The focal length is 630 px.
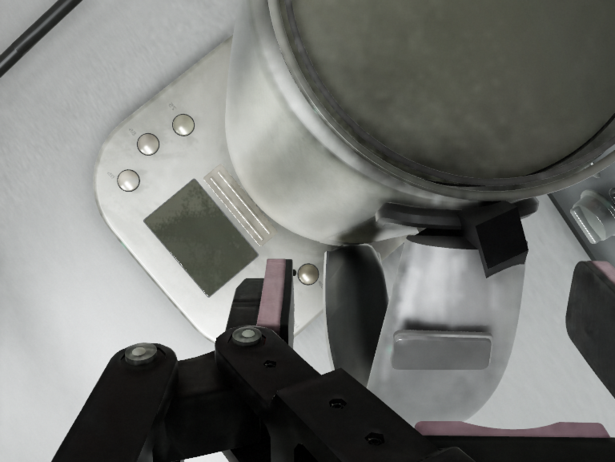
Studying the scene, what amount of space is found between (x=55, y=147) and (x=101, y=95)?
44mm

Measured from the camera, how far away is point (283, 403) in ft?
0.306

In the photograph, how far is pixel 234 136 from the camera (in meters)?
0.295

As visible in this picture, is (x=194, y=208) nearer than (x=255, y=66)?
No

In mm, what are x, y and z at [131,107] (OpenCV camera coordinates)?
(-111, -78, 399)

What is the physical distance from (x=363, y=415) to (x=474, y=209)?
0.304 feet

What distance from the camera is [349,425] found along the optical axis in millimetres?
87

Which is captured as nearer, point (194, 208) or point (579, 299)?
point (579, 299)

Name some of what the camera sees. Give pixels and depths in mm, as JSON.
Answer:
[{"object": "black power cable", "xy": [46, 19], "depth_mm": 340}]

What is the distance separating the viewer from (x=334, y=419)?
8.9cm

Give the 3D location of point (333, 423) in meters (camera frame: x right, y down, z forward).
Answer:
(0.004, 0.027, 0.088)

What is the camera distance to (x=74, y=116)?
397 millimetres

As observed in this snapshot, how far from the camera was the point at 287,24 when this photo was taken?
0.157m

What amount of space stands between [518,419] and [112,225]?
0.292 meters

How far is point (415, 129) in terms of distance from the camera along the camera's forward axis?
16.0cm

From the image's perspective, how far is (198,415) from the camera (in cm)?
11.1

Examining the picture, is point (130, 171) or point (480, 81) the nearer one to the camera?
point (480, 81)

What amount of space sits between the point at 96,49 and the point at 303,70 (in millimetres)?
282
